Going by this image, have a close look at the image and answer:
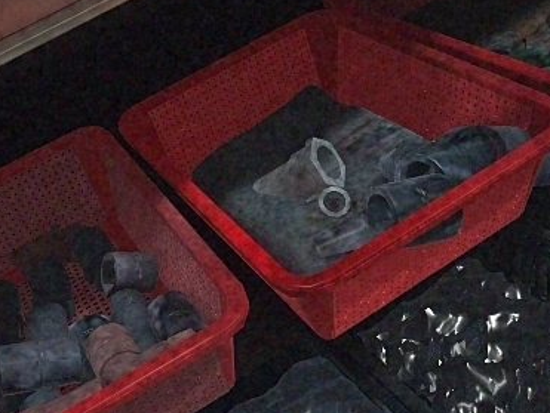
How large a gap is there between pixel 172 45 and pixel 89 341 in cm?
64.3

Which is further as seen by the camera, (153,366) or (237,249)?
(237,249)

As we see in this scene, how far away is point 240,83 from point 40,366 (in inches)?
15.14

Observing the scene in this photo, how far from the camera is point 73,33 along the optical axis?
3.900ft

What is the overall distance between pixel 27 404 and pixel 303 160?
322mm

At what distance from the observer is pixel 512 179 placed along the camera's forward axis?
57.1 cm

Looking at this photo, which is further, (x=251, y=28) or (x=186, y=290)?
(x=251, y=28)

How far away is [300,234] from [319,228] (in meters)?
0.018

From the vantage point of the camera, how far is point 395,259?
1.766 ft

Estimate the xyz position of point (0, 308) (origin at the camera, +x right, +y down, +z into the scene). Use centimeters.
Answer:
(-26.3, 9.8, 62.6)

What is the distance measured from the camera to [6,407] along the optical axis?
1.847 ft

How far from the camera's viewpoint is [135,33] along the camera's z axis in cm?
112.9

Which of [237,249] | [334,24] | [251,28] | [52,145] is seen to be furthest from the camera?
[251,28]

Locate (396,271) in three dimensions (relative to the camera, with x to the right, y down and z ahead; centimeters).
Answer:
(9.6, 5.2, 55.3)

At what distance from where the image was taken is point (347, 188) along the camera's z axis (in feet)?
2.136

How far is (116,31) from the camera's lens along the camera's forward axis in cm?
115.2

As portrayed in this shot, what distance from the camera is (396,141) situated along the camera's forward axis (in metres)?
0.680
